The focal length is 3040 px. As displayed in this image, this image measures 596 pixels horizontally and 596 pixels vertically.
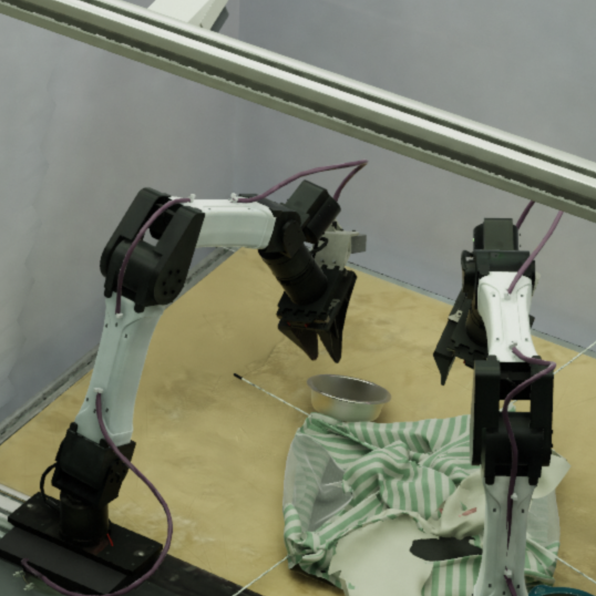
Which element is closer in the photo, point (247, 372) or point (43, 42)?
point (43, 42)

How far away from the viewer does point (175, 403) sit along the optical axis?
13.820 feet

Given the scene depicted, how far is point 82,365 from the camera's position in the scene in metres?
4.32

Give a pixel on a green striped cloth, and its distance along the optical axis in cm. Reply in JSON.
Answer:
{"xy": [381, 507], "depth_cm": 398.8}

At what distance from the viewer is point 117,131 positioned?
4246 millimetres

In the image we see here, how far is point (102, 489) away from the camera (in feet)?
12.65

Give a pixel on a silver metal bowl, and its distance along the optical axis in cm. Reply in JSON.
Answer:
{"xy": [341, 407], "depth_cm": 411.9}

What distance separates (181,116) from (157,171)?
0.09 m

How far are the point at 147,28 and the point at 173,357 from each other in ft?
4.20

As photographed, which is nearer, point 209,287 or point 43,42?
point 43,42

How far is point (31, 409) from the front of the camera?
4.24 m

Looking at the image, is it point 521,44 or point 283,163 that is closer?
point 521,44

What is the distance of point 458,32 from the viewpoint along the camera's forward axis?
4216 mm

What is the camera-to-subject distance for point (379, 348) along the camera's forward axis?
4.33 meters

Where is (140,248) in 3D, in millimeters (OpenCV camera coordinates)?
(-197, -61, 3791)

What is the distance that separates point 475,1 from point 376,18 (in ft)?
0.57

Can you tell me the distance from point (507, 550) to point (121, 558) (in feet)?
1.91

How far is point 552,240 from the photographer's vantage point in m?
4.30

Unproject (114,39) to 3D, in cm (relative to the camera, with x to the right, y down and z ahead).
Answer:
(-18.7, -26.4, 310.8)
